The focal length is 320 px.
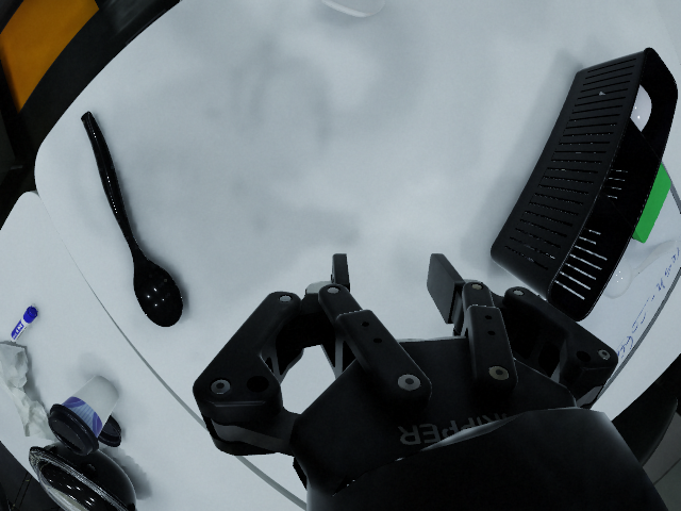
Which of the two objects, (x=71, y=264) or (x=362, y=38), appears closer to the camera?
(x=362, y=38)

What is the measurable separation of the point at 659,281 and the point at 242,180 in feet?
1.978

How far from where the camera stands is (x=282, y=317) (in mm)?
107

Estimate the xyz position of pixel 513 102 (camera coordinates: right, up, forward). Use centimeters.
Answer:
(17.4, 15.4, 26.3)

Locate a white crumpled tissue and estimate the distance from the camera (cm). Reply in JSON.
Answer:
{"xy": [17, 358], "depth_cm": 31.6}

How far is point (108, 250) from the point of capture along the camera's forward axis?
0.293m

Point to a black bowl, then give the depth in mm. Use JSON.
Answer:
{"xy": [99, 471], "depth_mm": 341}

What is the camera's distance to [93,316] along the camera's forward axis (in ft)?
1.043

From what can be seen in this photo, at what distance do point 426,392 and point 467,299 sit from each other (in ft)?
0.189

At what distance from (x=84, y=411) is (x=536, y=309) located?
0.466m

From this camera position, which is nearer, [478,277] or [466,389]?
[466,389]

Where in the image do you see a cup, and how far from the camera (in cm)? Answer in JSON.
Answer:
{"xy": [98, 398], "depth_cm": 30.9}

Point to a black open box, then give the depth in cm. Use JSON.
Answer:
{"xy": [554, 190], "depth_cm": 23.7}

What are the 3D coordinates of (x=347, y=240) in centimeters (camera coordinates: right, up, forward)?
(0.6, 1.4, 29.9)

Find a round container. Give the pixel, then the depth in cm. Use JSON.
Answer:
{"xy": [92, 496], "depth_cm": 29.7}

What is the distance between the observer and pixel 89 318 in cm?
31.9

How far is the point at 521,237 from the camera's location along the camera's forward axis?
0.260 meters

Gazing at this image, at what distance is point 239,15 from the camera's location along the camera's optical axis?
0.232 m

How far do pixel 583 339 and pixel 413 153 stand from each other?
0.227m

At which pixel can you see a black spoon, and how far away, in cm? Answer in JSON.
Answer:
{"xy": [153, 293], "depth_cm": 30.4}

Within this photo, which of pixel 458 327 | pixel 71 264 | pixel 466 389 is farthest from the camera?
pixel 71 264

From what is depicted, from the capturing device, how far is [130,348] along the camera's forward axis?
1.085 ft

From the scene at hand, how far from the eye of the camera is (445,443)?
41mm
